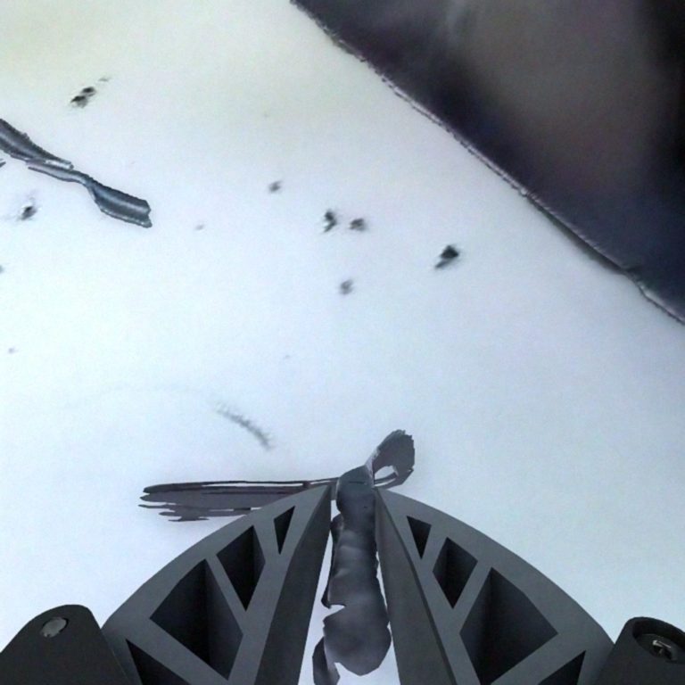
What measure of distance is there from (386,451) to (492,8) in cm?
30.5

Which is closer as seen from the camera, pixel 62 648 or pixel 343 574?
pixel 62 648

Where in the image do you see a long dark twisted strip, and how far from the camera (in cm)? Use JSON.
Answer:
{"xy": [20, 144], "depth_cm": 29.0}

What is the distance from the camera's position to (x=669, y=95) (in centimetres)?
22.4

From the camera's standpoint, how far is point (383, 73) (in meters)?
0.333

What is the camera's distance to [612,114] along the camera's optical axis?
24.0 cm

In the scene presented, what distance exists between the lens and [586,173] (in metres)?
0.249

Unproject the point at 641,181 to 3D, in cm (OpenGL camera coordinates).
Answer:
(14.9, 8.0, -23.2)

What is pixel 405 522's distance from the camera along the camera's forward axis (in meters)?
0.090

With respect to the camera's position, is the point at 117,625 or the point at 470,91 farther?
the point at 470,91

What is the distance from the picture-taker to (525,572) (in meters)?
0.072

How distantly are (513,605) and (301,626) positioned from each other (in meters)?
0.037

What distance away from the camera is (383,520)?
98 millimetres

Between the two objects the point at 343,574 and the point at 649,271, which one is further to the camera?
the point at 649,271

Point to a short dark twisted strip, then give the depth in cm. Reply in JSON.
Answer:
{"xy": [364, 618], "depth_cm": 9.2}

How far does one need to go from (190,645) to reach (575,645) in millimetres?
56

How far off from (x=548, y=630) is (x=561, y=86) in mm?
286

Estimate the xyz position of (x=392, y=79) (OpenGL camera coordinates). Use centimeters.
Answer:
(3.5, 18.6, -32.9)

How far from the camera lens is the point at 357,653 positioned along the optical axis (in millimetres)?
92
